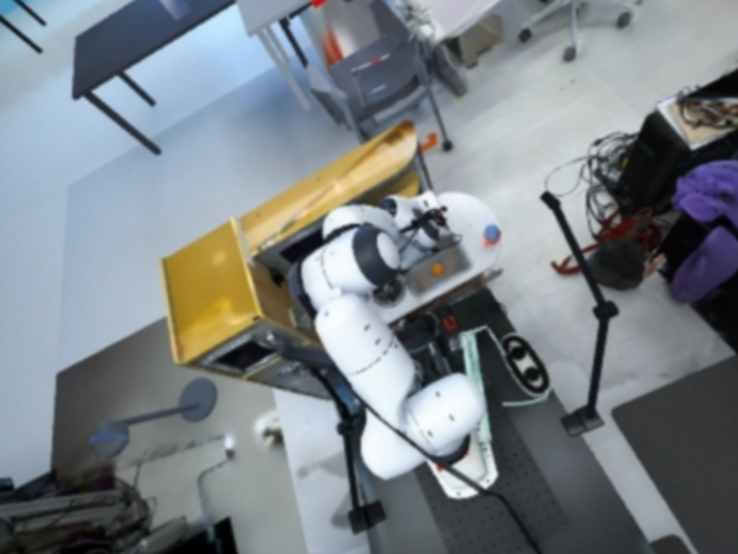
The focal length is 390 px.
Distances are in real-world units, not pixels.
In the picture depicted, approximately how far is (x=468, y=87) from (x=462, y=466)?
7.682 feet

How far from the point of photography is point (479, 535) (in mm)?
952

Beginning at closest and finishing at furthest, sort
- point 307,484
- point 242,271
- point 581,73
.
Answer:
point 242,271 < point 307,484 < point 581,73

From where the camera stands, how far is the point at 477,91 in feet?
8.045

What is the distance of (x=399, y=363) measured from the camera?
2.126ft

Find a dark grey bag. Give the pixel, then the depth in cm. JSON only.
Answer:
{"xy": [627, 248], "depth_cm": 145.8}

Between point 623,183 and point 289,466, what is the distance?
6.850 ft

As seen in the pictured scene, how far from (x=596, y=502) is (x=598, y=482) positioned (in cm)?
4.4

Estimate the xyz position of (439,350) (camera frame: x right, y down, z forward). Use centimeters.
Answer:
(20.7, 21.7, 112.9)

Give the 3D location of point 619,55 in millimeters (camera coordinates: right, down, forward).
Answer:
(1461, -1289, 2188)

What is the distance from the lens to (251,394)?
7.090ft

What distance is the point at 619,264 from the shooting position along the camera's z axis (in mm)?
1497

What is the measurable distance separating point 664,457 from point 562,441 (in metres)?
0.816

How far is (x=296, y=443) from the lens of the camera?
77.26 inches

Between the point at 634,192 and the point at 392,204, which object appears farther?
the point at 634,192

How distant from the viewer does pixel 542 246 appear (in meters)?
1.909

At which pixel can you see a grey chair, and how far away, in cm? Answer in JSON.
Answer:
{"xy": [363, 74], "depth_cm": 168.6}

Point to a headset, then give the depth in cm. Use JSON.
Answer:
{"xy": [529, 363], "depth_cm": 101.2}

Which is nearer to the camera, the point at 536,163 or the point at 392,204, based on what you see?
the point at 392,204

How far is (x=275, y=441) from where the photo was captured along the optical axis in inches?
79.00
